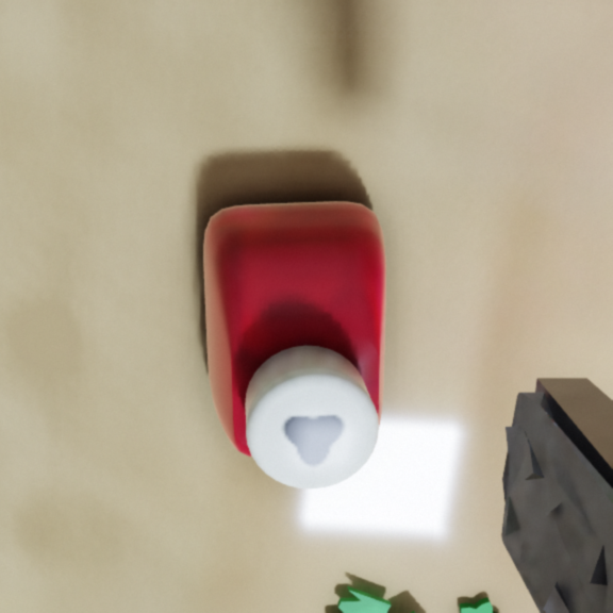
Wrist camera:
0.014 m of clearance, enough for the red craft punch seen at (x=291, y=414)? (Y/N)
N
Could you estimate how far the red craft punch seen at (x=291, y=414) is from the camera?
0.108 m
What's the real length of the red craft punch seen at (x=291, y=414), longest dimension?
0.037 m
